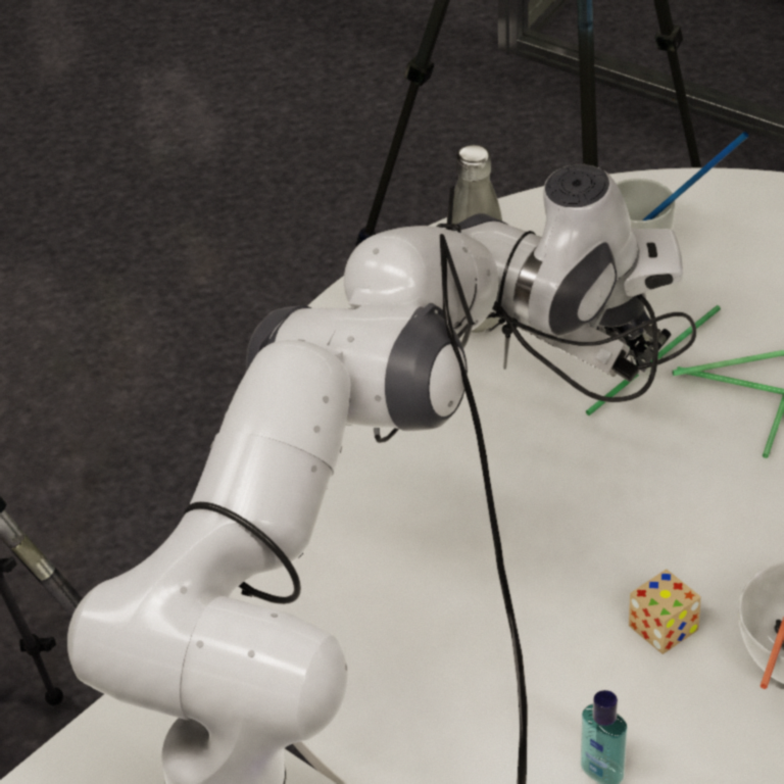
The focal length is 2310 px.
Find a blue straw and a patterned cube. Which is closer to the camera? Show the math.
Blue straw: at (651, 213), depth ≈ 289.4 cm
Patterned cube: at (673, 621), depth ≈ 244.2 cm
Comparison: 244.2 < 289.4
Closer to the camera: patterned cube
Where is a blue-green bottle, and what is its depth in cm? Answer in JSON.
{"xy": [600, 753], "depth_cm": 230.9}
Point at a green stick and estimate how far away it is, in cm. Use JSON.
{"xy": [747, 359], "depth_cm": 278.4}
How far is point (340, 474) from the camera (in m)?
2.686
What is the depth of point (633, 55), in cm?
456.8
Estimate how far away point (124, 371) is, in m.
3.935
